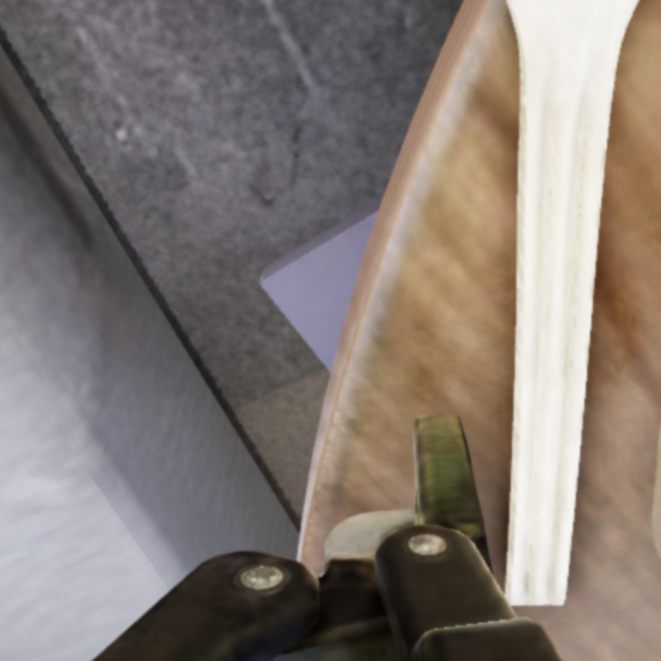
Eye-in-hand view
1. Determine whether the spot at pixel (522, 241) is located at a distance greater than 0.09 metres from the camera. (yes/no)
yes
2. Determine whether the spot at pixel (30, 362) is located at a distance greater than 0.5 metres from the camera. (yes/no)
yes
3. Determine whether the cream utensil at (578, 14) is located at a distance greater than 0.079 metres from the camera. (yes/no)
yes
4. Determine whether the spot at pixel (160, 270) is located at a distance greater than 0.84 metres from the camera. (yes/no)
yes
